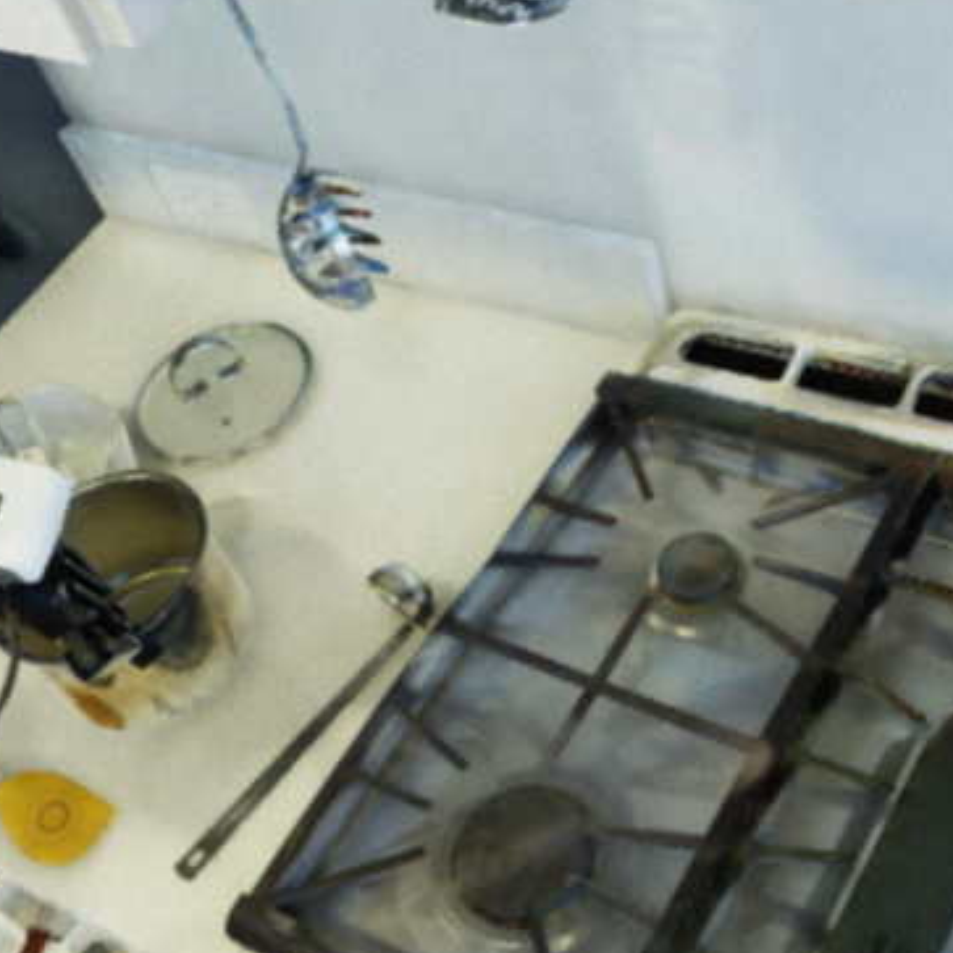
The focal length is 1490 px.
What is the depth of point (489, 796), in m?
1.032
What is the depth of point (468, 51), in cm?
112.7
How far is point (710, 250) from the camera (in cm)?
116.0
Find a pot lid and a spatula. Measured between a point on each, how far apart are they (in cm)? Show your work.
Pot lid: pixel (190, 402), depth: about 132.9 cm
Spatula: pixel (30, 804), depth: about 112.4 cm
Offset in the image plane: about 34.0 cm
Depth offset = 132.9 - 112.4 = 20.5 cm
Straight-line distance = sqrt(offset in the image plane^2 + depth offset^2) = sqrt(34.0^2 + 20.5^2) = 39.7 cm
